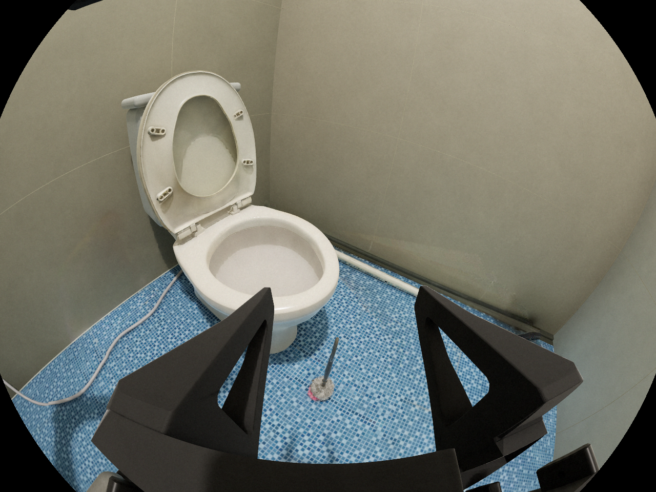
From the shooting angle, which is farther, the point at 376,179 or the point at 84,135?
the point at 376,179

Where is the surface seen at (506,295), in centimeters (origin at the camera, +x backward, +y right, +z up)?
(-93.7, 86.5, -24.2)

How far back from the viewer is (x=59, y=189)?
409mm

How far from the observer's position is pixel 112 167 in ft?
1.88

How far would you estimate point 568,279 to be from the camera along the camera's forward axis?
28.00 inches

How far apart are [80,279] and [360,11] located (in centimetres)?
152.8

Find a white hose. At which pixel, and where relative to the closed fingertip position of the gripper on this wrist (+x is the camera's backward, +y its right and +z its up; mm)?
(134, 326), offset (-591, -763, -289)

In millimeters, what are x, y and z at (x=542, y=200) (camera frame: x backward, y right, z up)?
(-674, 841, 180)

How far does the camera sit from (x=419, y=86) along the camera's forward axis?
741mm

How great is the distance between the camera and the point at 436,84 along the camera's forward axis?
704 mm

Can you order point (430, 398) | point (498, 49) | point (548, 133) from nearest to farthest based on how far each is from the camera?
point (430, 398) → point (498, 49) → point (548, 133)

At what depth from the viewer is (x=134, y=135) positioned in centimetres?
46.2

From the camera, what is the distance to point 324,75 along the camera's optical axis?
0.90 m

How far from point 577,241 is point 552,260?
150mm

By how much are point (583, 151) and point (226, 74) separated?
1.47 metres

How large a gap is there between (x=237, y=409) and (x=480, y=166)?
100.7cm

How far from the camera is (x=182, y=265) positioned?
1.721 ft

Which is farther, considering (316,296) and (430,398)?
(316,296)
